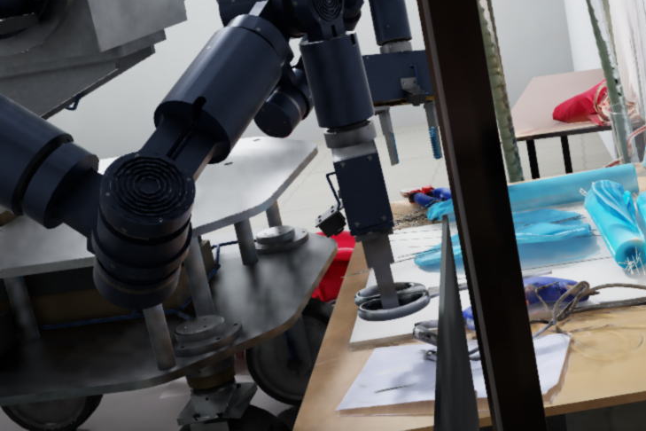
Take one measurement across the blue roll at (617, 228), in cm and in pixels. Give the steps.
Physical size ≈ 4.7 cm
Endpoints: (602, 237), (635, 219)
Size in pixels = √((635 − 602)² + (237 − 219)²) = 38 px
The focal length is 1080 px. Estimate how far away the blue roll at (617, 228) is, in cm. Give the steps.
Depth = focal length × physical size ÷ size in pixels = 1080 × 4.7 ÷ 38 = 133.6 cm
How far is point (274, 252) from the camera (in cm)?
151.9
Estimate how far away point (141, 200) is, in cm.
86.1
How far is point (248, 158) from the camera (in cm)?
147.5
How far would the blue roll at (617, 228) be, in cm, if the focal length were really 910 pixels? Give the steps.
Depth = focal length × physical size ÷ size in pixels = 910 × 4.7 ÷ 38 = 112.6 cm
